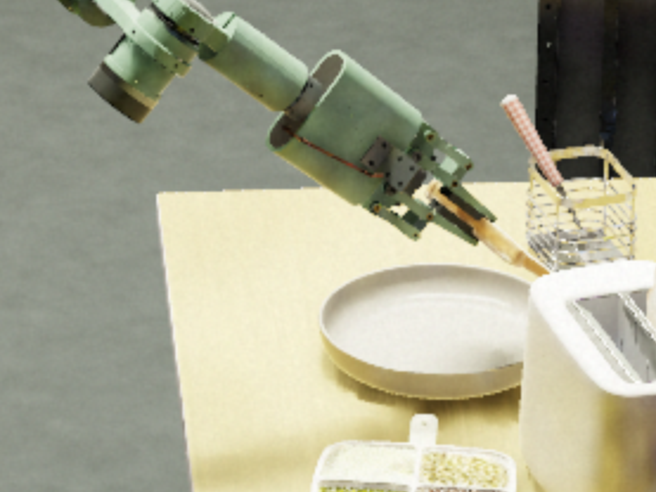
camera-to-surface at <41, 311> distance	6.21 m
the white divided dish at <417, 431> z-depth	4.36 m
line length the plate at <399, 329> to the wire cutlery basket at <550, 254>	0.16 m
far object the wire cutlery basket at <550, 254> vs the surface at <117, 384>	the surface at <117, 384>
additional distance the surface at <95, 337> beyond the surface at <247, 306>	1.54 m
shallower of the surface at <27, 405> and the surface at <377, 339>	the surface at <377, 339>
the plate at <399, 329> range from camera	4.55 m
